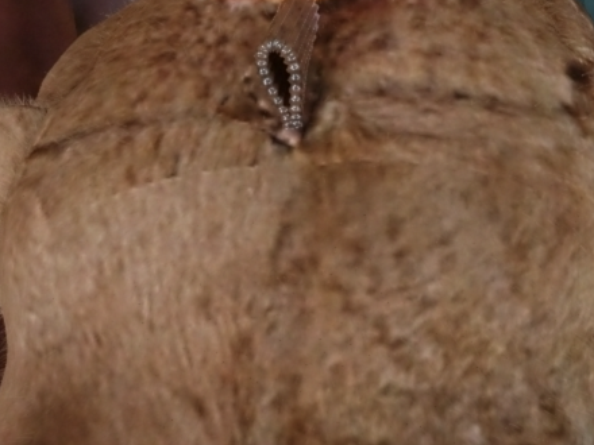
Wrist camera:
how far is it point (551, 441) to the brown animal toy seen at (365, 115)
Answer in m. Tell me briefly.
About 0.030 m apart.
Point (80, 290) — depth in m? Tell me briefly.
0.068 m.
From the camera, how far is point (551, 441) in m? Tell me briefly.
I'd estimate 0.068 m.
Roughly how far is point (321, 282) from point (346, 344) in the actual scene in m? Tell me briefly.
Close to 0.005 m.
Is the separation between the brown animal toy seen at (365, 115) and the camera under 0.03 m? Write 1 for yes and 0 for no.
0
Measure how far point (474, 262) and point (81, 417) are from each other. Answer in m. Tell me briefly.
That's roughly 0.033 m.
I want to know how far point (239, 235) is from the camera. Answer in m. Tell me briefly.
I'd say 0.064 m.
